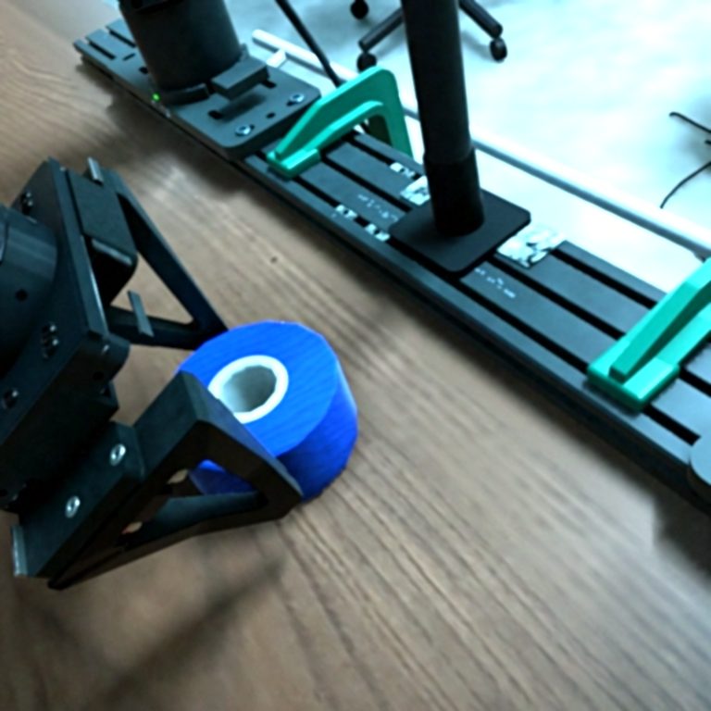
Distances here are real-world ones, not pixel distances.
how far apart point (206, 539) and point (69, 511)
4 inches
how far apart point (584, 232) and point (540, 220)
4 inches
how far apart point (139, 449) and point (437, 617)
5 inches
